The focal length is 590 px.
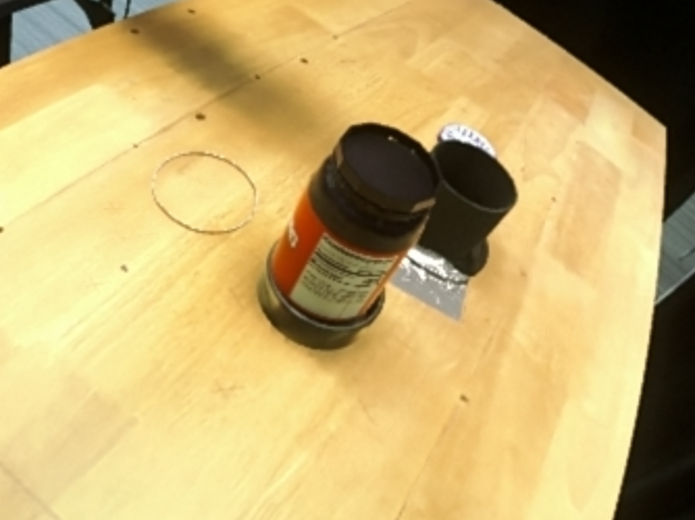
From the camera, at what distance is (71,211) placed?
0.362 m

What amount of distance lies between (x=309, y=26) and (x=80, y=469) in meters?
0.524

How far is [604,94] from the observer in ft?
2.820

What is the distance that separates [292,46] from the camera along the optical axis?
0.584 m

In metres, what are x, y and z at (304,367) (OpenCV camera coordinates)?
(-0.026, 0.067, 0.364)

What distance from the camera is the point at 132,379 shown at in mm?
313

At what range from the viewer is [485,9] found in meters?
0.883

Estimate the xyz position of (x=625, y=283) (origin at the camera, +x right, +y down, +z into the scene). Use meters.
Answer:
(0.284, 0.028, 0.555)

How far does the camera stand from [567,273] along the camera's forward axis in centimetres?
52.6

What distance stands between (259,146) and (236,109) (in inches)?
1.87

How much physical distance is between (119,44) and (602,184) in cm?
56.0

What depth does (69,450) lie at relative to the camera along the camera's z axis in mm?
274

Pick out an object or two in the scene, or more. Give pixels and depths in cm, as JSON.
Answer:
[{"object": "jar", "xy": [354, 215], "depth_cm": 29.7}]

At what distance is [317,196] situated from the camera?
0.309m

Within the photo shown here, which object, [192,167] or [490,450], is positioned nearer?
[490,450]

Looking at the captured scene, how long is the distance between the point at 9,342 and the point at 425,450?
0.850 ft
